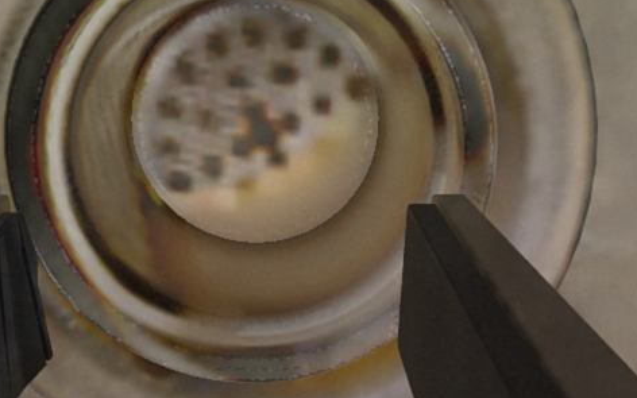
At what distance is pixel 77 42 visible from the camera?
10.7cm

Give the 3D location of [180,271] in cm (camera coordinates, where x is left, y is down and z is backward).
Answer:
(2.7, 1.4, -13.4)

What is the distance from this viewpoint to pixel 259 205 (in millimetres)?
155

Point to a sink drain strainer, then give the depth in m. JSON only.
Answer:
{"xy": [243, 154], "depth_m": 0.152}

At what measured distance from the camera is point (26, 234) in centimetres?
7.6

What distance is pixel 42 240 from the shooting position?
0.354 feet

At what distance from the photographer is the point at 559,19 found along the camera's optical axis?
109 mm

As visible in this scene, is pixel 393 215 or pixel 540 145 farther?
pixel 393 215

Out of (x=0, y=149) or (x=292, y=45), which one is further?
(x=292, y=45)

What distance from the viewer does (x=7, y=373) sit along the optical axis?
0.223 ft

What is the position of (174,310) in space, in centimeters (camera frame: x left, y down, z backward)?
(2.6, 2.0, -12.2)

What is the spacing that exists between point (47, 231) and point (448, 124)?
6.8 centimetres

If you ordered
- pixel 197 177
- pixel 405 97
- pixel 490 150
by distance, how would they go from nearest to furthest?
pixel 490 150
pixel 405 97
pixel 197 177

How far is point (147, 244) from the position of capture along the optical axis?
0.13 metres

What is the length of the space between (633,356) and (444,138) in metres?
0.05

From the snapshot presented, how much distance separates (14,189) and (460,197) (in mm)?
69

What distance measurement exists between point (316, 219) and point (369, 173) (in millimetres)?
16

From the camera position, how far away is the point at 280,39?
14.6 centimetres
